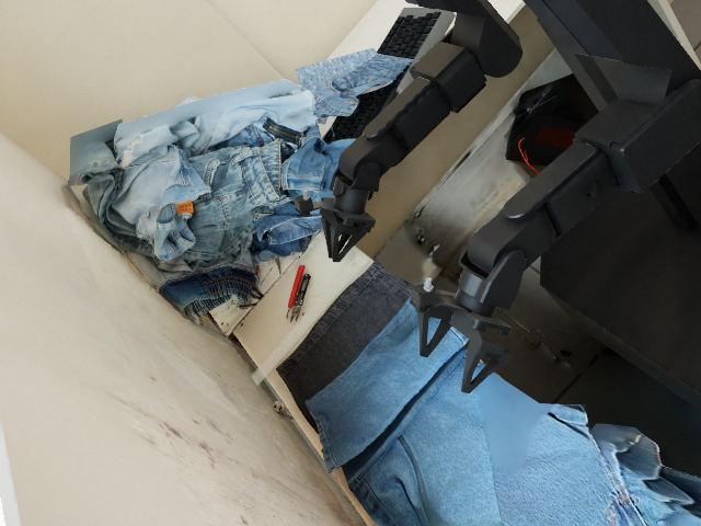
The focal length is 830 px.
Prompt: How far does the spot at (x=244, y=403) lie from the point of view of this shot? Roughly is fine.
Response: approximately 4 ft

Prompt: Tell me if the black denim trousers @ (x=368, y=294) is beyond 3 ft from the camera.
Response: yes

Prompt: Which of the two, the spot at (x=154, y=171) or the spot at (x=390, y=373), is further from the camera?
Response: the spot at (x=154, y=171)

